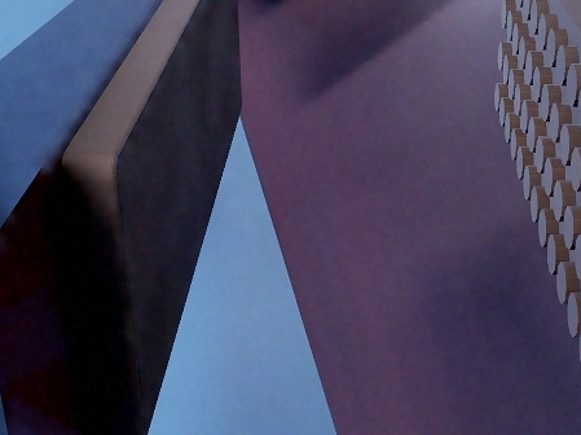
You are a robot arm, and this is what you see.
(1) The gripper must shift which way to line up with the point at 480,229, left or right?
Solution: right
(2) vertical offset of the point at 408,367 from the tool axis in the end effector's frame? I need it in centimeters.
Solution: 8.9 cm down
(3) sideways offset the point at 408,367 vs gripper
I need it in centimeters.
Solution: 1.0 cm to the right
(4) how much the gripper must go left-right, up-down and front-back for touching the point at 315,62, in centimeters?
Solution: 1.0 cm to the left; 3.8 cm down; 8.9 cm forward
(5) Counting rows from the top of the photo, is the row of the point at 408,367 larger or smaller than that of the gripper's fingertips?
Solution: larger
